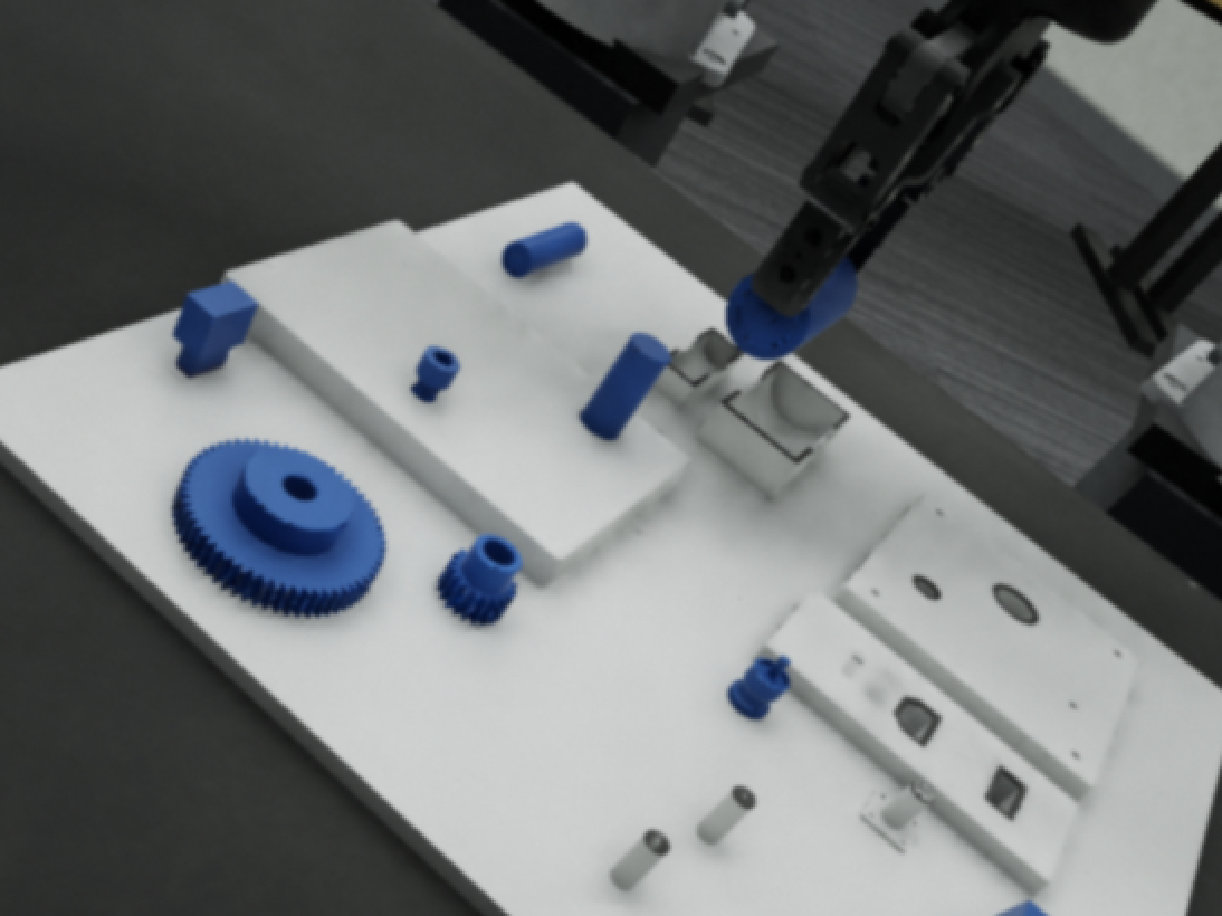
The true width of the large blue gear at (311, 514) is 6 cm.
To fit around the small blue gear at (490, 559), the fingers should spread 2 cm.
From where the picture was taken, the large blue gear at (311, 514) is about 38 cm away.
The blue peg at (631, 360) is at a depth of 46 cm.
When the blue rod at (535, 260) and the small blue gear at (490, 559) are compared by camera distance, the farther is the blue rod.
